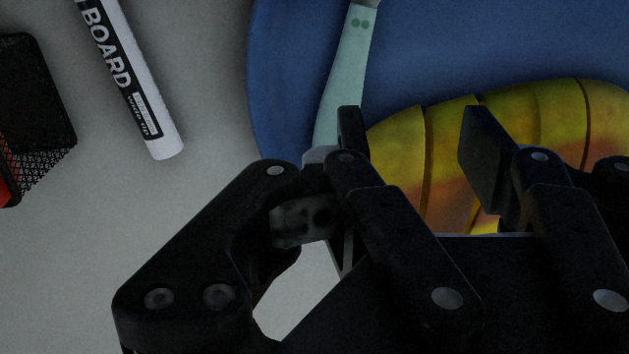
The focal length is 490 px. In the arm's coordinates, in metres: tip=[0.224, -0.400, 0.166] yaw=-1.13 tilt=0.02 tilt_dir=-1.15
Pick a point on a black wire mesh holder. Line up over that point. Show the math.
Black wire mesh holder: pixel (14, 200)
Spot straight below the gripper: (378, 63)
Gap right in the picture ≈ -0.159 m
Gap up in the picture ≈ -0.040 m
Picture right, in the arm's axes = (cos(yaw), sin(yaw)) = (cos(-1.13), sin(-1.13)) = (0.427, -0.904)
Picture up, in the arm's axes = (-sin(yaw), cos(yaw)) = (0.904, 0.427)
Move = gap right * picture right + gap up * picture up = -0.159 * (0.427, -0.904) + (-0.040) * (0.904, 0.427) = (-0.104, 0.127) m
Goal = tip + move = (0.224, -0.400) + (-0.104, 0.127) = (0.120, -0.273) m
Distance to move = sqrt((-0.104)^2 + 0.127^2) = 0.164 m
Lined up before the move (within 0.02 m)? 0.164 >= 0.02, so no
